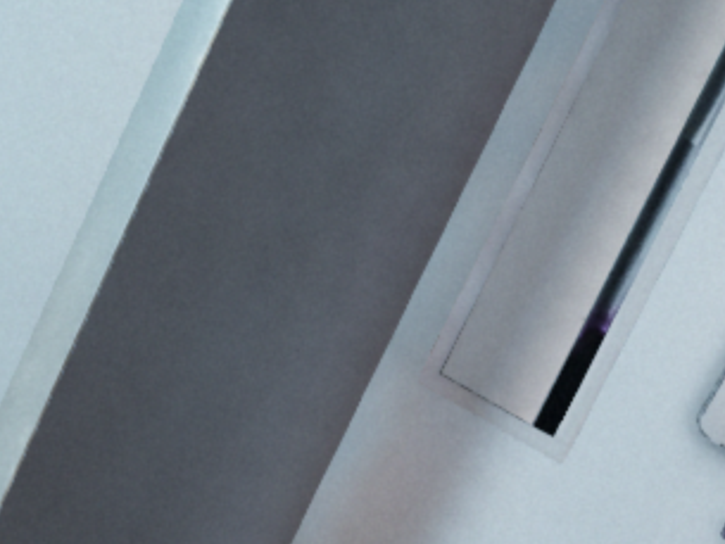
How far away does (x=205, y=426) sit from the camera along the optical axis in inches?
10.92

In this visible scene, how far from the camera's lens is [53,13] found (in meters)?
0.67

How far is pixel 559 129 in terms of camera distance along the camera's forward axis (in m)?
0.47

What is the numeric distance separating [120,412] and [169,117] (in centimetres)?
10.6

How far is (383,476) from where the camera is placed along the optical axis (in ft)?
1.62

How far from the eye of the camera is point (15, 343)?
2.116 ft

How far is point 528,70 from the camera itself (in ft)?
1.58

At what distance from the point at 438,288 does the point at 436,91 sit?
194 millimetres

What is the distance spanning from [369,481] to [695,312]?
26.6 cm

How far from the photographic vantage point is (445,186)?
42.6 centimetres

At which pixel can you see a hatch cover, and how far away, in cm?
(642, 124), 45.0 cm

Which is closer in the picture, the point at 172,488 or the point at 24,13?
the point at 172,488

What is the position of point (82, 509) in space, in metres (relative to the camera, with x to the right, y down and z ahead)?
(-0.101, 0.085, 0.223)

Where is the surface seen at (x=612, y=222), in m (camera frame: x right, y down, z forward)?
(0.178, -0.036, 0.452)

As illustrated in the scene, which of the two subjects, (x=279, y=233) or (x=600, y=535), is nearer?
(x=279, y=233)

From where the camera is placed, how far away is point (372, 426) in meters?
0.50

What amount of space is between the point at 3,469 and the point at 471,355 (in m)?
0.35

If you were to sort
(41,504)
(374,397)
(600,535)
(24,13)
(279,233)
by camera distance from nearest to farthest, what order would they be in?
(41,504) < (279,233) < (600,535) < (374,397) < (24,13)
